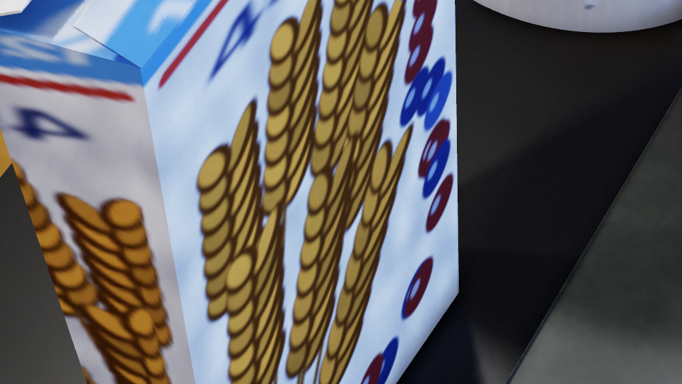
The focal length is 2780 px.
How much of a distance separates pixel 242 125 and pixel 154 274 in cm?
5.4

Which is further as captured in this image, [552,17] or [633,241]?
[552,17]

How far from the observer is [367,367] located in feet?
3.378

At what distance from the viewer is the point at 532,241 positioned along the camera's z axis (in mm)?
1105

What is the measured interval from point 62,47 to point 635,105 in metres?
0.413

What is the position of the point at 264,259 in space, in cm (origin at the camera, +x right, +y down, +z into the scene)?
(-2.5, 2.2, 90.8)

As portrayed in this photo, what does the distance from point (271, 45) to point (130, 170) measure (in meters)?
0.063

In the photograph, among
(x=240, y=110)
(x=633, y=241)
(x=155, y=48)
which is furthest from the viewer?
(x=633, y=241)

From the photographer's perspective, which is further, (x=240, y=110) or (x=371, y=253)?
(x=371, y=253)

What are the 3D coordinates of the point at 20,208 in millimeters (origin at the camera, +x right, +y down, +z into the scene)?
(-131, 7, 1131)

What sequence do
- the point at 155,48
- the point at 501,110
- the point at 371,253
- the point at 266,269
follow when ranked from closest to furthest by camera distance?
the point at 155,48 → the point at 266,269 → the point at 371,253 → the point at 501,110

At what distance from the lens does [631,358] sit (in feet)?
3.397

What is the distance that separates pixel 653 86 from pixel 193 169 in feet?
1.198

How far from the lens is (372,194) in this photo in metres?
0.973

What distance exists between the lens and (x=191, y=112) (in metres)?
0.821

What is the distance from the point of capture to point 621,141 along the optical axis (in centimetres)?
113.7

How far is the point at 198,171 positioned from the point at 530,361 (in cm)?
23.8

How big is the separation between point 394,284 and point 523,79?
6.68 inches

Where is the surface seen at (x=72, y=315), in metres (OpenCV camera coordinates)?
(-0.088, 0.040, 0.907)

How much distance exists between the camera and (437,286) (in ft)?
3.496

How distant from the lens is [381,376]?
1046 millimetres

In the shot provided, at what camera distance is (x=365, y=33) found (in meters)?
0.917

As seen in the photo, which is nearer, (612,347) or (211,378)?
(211,378)
